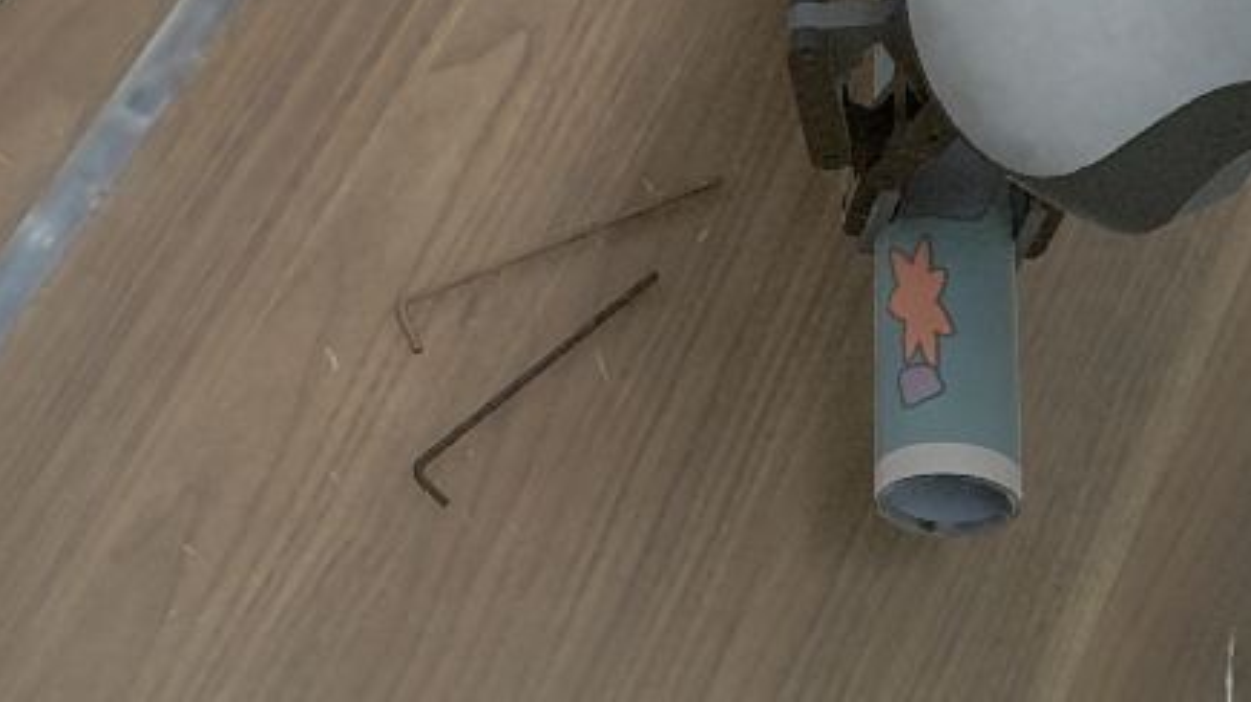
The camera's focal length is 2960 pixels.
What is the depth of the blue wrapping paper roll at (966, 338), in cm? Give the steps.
Real span ≈ 4.2 cm
Edges: (874, 338), (1017, 338)
Apparent span = 1017 - 874 = 143 px
Depth = focal length * real span / apparent span = 2960 * 4.2 / 143 = 86.9 cm
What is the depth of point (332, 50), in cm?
103.4
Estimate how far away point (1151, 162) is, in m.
0.593
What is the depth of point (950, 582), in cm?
93.8
